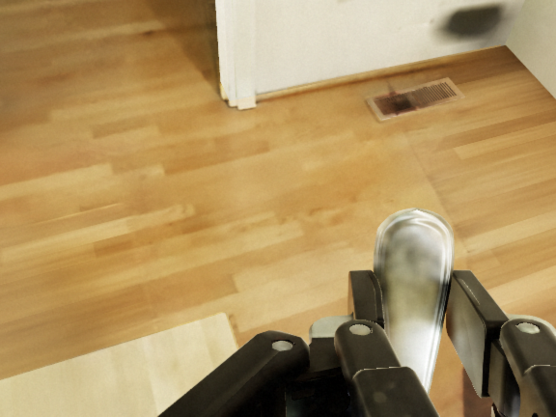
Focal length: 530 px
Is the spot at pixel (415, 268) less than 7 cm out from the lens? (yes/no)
No.
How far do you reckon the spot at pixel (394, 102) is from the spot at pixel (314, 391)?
They're about 192.0 cm apart.
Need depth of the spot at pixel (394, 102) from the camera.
The depth is 193.9 cm.
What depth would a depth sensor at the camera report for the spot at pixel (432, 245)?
Looks like 15.6 cm.
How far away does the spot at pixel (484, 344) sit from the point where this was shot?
Maybe 13.0 cm.
